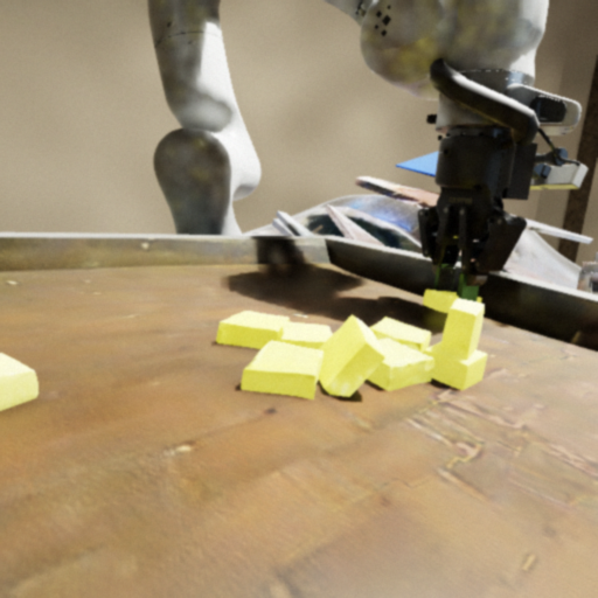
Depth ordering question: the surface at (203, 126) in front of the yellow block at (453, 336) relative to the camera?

No

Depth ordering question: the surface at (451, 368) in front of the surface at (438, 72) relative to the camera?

Yes

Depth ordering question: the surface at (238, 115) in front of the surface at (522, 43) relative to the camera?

No

